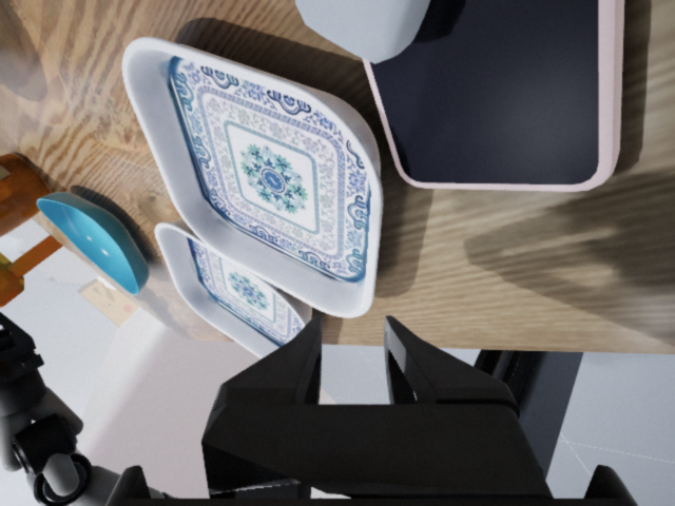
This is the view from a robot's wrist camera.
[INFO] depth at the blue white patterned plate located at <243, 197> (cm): 26.6
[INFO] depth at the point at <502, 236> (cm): 18.2
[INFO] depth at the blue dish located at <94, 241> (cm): 52.5
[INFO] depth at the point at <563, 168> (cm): 13.5
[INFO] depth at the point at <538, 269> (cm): 18.3
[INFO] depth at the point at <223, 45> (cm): 19.7
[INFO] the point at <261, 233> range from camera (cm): 28.4
